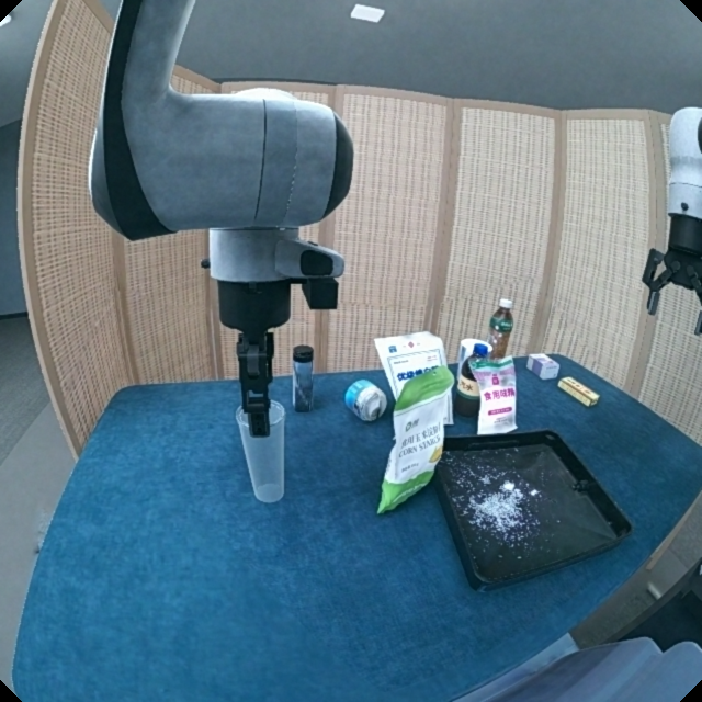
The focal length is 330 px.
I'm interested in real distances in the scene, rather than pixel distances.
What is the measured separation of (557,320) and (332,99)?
4.251 ft

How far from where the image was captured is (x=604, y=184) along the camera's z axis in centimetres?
84.1

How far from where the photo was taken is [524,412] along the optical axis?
67.2cm

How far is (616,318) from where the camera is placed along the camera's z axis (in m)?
0.92

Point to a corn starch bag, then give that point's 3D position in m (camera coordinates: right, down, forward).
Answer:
(419, 428), at (0.088, 0.099, 0.410)

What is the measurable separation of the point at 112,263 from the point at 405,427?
0.92 meters

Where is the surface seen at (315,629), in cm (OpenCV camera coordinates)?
(-3.7, 28.7, 25.6)

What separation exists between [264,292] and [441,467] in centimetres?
39.1

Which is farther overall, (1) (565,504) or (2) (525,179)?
(2) (525,179)

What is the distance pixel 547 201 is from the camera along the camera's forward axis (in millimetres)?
1062

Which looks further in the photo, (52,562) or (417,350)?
(417,350)

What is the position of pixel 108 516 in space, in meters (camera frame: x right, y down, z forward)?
(-0.340, 0.231, 0.336)

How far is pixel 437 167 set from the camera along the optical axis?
47.35 inches

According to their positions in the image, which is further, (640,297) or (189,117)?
(640,297)

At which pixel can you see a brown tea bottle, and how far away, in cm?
(504,320), 73.5 cm

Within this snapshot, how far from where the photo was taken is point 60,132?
38.2 centimetres

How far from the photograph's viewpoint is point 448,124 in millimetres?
1126

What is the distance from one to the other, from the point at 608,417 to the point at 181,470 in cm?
93.9

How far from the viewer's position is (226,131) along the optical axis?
5.75 inches

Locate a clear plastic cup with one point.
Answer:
[271, 451]

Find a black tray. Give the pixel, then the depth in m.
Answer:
[524,486], 0.456 m
